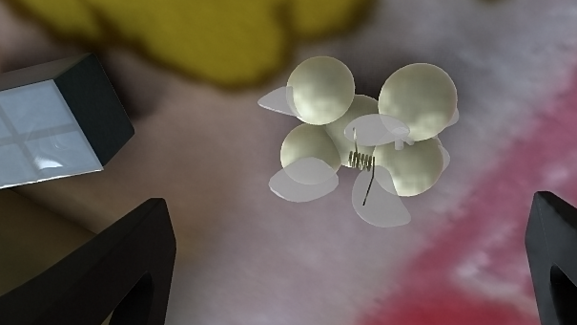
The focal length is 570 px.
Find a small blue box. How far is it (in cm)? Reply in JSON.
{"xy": [72, 119], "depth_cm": 15.2}
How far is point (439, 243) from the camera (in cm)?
19.2
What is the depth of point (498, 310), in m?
0.21
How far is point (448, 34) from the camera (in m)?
0.16
